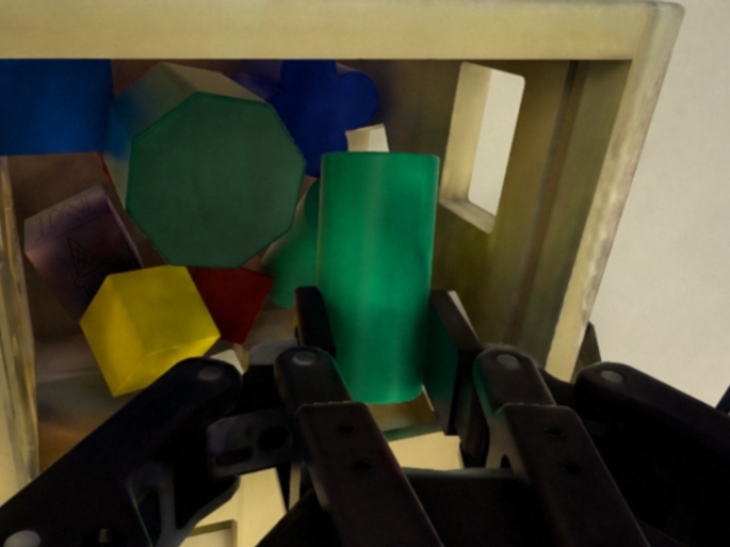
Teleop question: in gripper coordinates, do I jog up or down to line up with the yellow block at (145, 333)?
down
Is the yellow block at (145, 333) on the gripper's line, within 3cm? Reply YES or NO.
NO
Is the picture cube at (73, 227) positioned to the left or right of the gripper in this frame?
left
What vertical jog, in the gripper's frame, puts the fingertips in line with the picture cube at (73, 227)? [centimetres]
up: 1.2cm
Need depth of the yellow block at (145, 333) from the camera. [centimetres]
~19.8cm
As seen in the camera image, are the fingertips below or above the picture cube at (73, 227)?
below
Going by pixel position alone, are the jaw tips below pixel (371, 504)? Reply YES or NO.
NO
